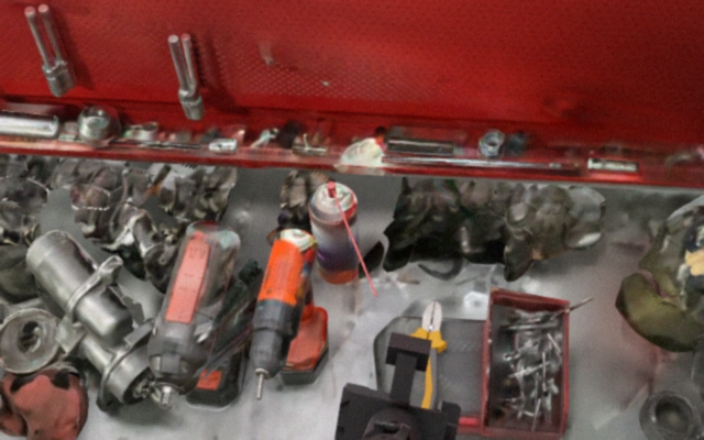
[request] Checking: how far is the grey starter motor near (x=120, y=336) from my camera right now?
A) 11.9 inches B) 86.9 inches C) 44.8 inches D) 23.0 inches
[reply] C
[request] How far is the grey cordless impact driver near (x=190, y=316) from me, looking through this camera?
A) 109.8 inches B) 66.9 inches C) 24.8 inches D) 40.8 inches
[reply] D
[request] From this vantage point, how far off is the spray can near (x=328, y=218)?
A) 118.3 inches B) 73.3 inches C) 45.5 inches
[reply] C
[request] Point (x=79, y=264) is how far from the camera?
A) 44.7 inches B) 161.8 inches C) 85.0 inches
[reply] A
